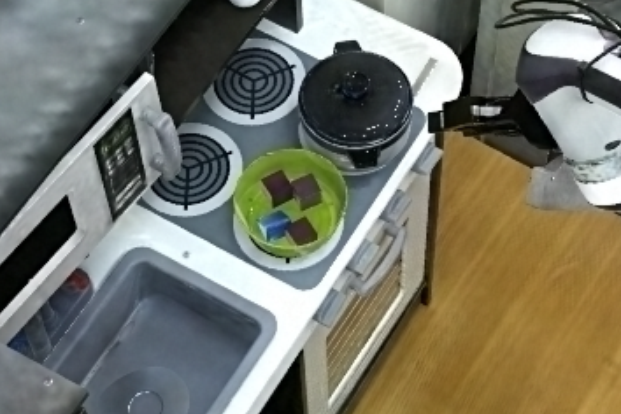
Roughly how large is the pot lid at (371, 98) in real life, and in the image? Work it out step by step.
Actual size ≈ 12.2 cm
Edge pixels: (298, 98), (412, 98)
Size in the image = 412 − 298 = 114 px
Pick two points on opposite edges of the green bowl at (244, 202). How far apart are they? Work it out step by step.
Actual size ≈ 12.2 cm
Edge pixels: (252, 239), (330, 161)
Size in the image = √((330 − 252)² + (239 − 161)²) = 110 px
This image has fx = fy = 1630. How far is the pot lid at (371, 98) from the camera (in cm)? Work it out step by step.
Depth = focal length × actual size ÷ size in the image = 1630 × 12.2 ÷ 114 = 174.4 cm
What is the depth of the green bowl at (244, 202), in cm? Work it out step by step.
Depth = focal length × actual size ÷ size in the image = 1630 × 12.2 ÷ 110 = 180.8 cm
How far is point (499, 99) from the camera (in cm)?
161.7
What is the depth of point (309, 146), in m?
1.774
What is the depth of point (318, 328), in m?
1.811
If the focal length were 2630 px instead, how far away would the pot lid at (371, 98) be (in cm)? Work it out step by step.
Depth = focal length × actual size ÷ size in the image = 2630 × 12.2 ÷ 114 = 281.5 cm
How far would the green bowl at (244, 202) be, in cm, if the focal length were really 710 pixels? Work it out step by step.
Depth = focal length × actual size ÷ size in the image = 710 × 12.2 ÷ 110 = 78.7 cm
